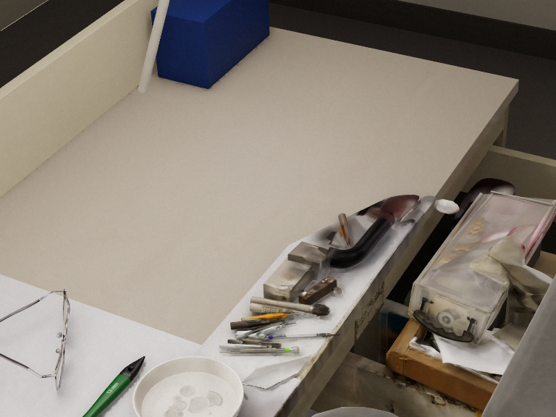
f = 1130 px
[INFO] larger camera distance the spot at pixel (552, 373) or the grey block at pixel (303, 255): the grey block at pixel (303, 255)
[INFO] camera range to the spot at pixel (164, 33): 1.6 metres
[INFO] camera-to-metal eyeglasses at pixel (62, 353) distance: 1.1 metres
[INFO] depth at the brown case holder block at pixel (317, 292): 1.2 metres
